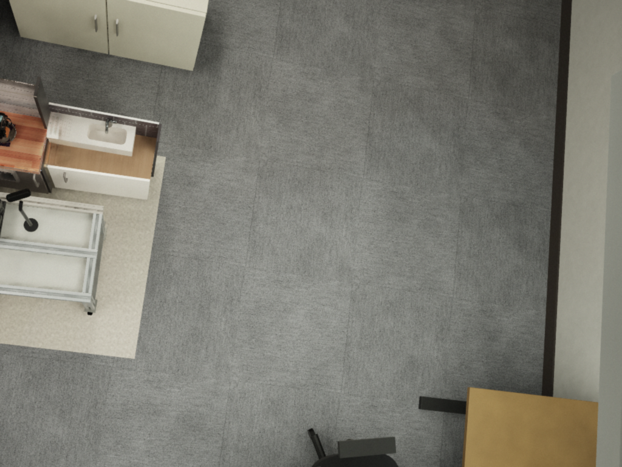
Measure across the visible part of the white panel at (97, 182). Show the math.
True size ~ 46.1 cm
Opposite edges: (51, 176), (148, 189)
Apparent size = sqrt((148 - 51)**2 + (189 - 176)**2) = 98 px
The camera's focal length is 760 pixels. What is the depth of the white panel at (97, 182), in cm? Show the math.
Distance from the camera = focal length * true size / apparent size = 760 * 46.1 / 98 = 357.5 cm
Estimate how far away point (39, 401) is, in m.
3.696
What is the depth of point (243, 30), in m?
4.266
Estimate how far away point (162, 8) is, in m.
3.429
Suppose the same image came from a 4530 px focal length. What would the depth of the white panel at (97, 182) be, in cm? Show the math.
Distance from the camera = focal length * true size / apparent size = 4530 * 46.1 / 98 = 2130.9 cm
